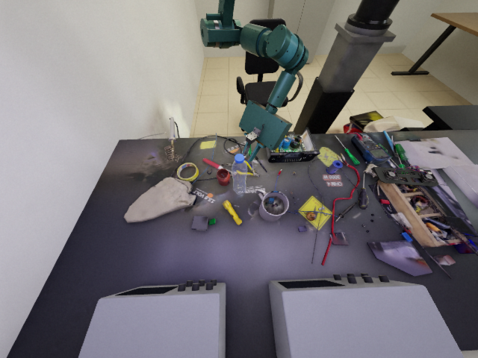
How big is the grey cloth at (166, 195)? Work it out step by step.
True size ≈ 25.2 cm
Edge pixels: (128, 208), (192, 187)
Size in the image = √((192 − 128)² + (208 − 187)²) = 67 px
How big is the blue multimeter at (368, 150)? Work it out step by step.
True size ≈ 17.1 cm
Edge pixels: (354, 135), (381, 163)
Size in the image = √((381 − 354)² + (163 − 135)²) = 39 px
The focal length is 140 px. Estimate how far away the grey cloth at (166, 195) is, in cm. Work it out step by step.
Distance from the camera = focal length × true size / size in the image = 140 × 25.2 / 67 = 52.7 cm
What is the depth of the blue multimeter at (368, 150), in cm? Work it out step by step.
Distance from the camera = focal length × true size / size in the image = 140 × 17.1 / 39 = 61.4 cm
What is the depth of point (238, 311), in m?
0.401
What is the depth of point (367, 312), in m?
0.279
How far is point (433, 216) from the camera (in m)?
0.485
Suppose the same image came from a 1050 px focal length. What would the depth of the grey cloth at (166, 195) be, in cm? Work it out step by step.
Distance from the camera = focal length × true size / size in the image = 1050 × 25.2 / 67 = 394.9 cm
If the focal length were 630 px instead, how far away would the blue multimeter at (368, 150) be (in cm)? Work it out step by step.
Distance from the camera = focal length × true size / size in the image = 630 × 17.1 / 39 = 276.2 cm
